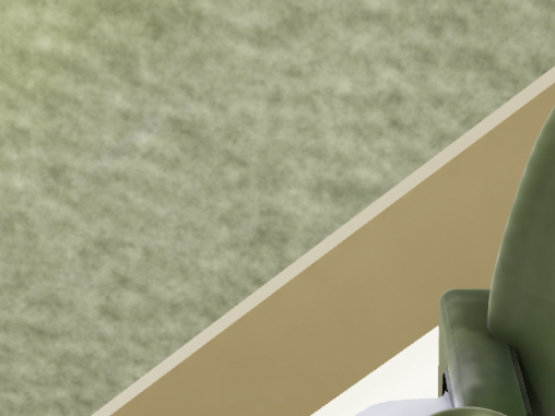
[INFO] range the surface at (347, 19) to the surface at (529, 256): 57 cm
[INFO] the surface at (380, 228) camera depth: 56 cm
[INFO] extra depth of the surface at (347, 19) over the surface at (150, 381): 9 cm
[INFO] the surface at (343, 285) depth from viewpoint: 58 cm
[INFO] the surface at (529, 256) compared to the surface at (118, 214), nearer: the surface at (529, 256)
[INFO] the surface at (24, 116) depth estimate: 73 cm
